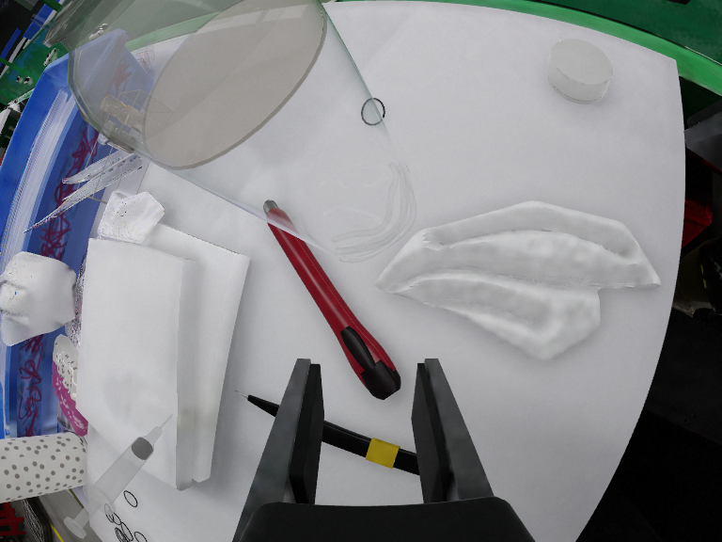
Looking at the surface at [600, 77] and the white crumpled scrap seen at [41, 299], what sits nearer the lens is the surface at [600, 77].
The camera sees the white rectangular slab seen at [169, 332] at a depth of 18 cm.
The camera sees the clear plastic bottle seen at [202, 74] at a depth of 5 cm.
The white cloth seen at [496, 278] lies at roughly 15 cm from the camera.
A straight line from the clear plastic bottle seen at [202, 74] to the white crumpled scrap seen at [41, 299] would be 34 cm long.
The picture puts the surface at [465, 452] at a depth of 7 cm.
